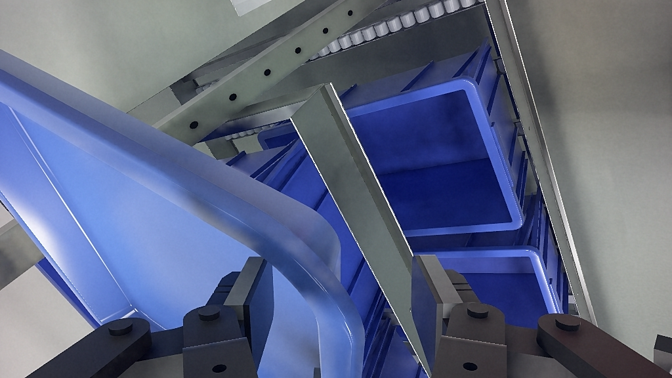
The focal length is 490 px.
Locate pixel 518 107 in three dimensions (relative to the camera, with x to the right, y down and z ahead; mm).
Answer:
(371, -165, 991)

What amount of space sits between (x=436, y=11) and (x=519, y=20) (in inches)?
9.99

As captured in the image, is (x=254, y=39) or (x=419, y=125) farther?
(x=254, y=39)

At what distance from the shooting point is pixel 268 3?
79.0 centimetres

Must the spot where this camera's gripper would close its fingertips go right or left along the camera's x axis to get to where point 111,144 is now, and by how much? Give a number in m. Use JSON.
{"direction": "left", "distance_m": 0.065}

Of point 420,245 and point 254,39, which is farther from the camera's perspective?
point 254,39

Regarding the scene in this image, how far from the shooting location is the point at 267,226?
11.5 centimetres

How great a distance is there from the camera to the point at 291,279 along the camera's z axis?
0.398 feet

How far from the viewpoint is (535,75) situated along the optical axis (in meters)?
1.198

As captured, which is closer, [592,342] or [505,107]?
[592,342]

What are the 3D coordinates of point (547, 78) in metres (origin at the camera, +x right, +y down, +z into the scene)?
(0.516, -0.270, 1.185)

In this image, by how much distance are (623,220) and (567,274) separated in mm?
265

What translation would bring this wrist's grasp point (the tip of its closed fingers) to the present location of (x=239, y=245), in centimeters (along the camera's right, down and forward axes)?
(-4.2, -0.9, 4.5)

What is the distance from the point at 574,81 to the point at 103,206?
3.767 ft

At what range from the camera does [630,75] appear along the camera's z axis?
1.071 metres

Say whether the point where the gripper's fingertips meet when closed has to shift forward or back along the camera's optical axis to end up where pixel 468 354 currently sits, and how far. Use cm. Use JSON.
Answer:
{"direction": "back", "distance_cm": 6.7}

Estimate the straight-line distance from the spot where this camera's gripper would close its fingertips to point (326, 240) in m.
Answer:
0.022

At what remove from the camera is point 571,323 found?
105mm

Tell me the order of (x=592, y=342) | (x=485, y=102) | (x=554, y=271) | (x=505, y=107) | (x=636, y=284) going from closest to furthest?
1. (x=592, y=342)
2. (x=485, y=102)
3. (x=505, y=107)
4. (x=554, y=271)
5. (x=636, y=284)

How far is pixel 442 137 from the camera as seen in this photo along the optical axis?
118.8 cm

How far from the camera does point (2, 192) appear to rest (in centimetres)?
28.9

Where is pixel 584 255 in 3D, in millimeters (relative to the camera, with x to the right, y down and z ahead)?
(743, 199, 1455)

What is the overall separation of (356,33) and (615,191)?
0.785m

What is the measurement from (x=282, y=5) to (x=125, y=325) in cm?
78.1

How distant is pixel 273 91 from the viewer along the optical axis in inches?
72.33

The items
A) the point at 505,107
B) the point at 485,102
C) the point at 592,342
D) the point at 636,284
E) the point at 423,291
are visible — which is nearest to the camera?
the point at 592,342

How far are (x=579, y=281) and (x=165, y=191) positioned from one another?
1361mm
